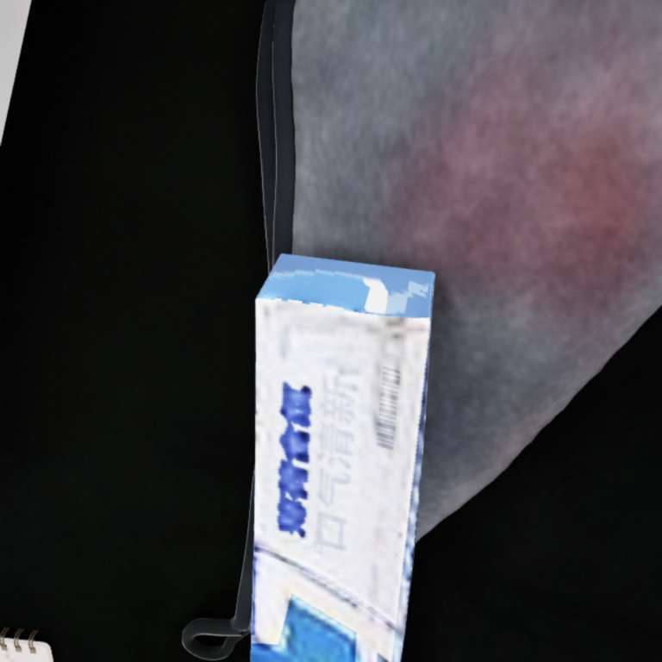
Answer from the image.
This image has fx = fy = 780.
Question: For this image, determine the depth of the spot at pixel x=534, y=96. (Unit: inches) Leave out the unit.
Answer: 9.5

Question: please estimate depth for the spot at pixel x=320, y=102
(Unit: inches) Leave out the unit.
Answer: 10.7

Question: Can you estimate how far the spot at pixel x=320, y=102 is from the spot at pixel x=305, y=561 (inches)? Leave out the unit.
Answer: 6.3

